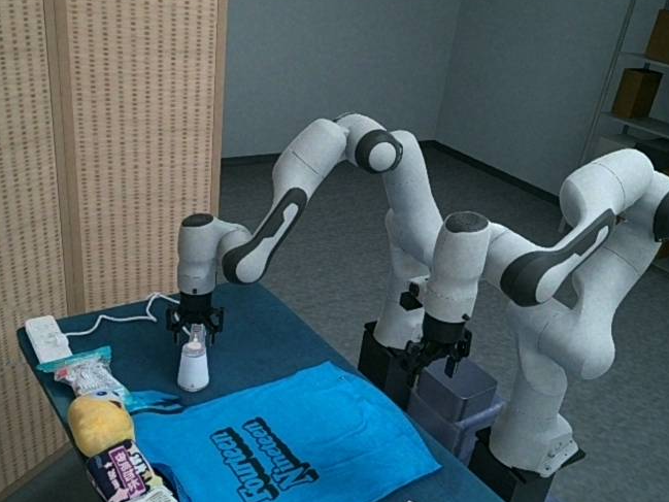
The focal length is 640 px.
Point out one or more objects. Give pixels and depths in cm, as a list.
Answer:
- white steamer (195, 362): 152.1 cm
- yellow plush toy (87, 417): 128.8 cm

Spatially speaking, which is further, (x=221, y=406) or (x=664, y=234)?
(x=221, y=406)

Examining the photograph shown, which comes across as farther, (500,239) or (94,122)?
(94,122)

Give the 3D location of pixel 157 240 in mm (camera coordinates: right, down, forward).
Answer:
(-597, -34, 2174)

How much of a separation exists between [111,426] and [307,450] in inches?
16.37

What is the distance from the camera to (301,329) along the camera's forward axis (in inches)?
72.66

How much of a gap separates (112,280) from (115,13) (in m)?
0.845

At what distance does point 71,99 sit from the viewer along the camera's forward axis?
184.1 centimetres

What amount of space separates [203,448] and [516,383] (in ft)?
2.291

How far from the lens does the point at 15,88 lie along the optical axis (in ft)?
5.559

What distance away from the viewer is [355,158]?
1458 mm

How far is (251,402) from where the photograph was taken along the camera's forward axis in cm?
153.1

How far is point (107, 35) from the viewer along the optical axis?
1.819 m

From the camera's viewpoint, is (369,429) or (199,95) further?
(199,95)

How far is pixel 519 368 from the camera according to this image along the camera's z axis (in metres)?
1.384

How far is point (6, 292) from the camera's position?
1862 mm

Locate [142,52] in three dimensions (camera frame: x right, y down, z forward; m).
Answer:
(-0.555, -0.576, 1.885)
